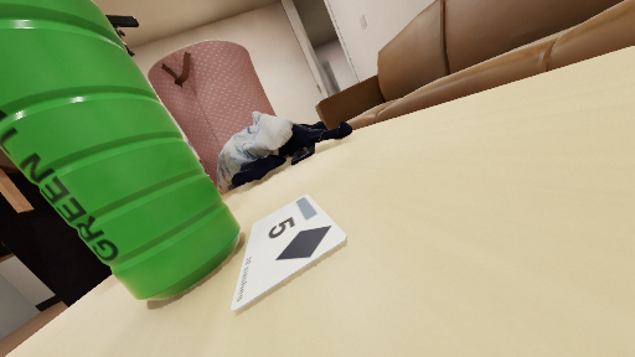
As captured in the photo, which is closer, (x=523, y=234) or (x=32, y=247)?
(x=523, y=234)

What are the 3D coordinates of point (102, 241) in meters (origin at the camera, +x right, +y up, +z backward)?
(-0.094, -0.027, -0.082)

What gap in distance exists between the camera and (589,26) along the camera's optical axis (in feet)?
1.06

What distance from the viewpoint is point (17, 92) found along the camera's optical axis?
68 mm

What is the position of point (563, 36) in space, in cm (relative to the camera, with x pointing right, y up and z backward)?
(47.0, 27.1, -35.6)

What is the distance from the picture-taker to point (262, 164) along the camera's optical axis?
41.8 centimetres

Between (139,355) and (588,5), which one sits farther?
(588,5)

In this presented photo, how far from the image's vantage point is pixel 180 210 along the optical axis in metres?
0.09

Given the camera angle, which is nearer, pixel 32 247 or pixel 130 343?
pixel 130 343

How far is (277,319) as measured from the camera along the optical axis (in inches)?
2.17

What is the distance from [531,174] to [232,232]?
0.14 m

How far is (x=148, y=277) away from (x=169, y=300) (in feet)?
0.07

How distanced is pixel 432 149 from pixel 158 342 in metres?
0.17

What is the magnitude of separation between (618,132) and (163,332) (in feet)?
0.59

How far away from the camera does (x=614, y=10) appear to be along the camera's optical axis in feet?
1.00

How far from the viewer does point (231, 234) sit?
0.368 feet

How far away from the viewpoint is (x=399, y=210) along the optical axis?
77mm
